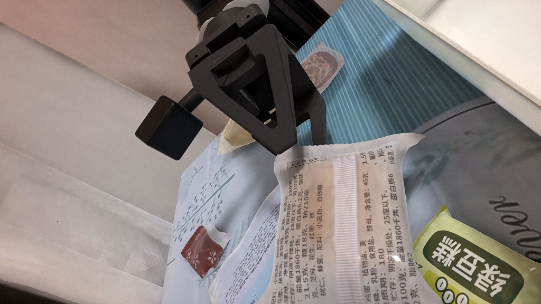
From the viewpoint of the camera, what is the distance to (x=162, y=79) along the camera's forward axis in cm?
122.8

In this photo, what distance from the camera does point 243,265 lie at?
296 millimetres

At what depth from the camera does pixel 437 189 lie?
0.743 feet

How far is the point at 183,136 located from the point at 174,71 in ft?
3.521

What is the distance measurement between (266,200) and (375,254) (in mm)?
150

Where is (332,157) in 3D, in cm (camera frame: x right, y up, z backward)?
(3.8, -0.3, -22.8)

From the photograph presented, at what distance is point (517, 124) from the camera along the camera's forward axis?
20.7cm

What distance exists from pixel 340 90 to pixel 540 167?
20.3 centimetres

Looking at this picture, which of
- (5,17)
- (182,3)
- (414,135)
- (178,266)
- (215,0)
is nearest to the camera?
(414,135)

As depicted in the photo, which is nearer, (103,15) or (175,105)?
(175,105)

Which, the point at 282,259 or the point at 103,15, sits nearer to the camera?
the point at 282,259

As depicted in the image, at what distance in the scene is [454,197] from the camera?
215mm

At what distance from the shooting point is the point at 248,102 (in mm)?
288

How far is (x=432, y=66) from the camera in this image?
28.3cm

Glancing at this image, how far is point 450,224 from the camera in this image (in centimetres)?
18.8

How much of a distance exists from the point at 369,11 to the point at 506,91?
0.298 m

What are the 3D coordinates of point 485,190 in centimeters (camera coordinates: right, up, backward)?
(11.8, -2.1, -20.3)
